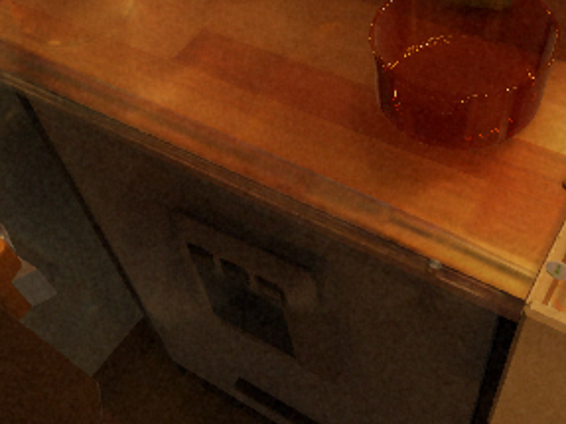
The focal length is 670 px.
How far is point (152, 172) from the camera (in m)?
0.41
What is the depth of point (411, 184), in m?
0.30
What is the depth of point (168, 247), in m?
0.50
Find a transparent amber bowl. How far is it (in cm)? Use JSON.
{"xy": [480, 44], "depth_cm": 35.0}
